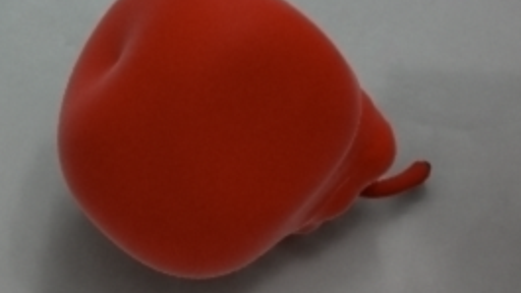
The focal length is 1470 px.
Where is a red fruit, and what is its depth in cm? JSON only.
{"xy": [270, 148], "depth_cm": 36.3}
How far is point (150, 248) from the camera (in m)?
0.373
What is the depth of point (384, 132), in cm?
40.0
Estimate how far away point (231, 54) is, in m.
0.356
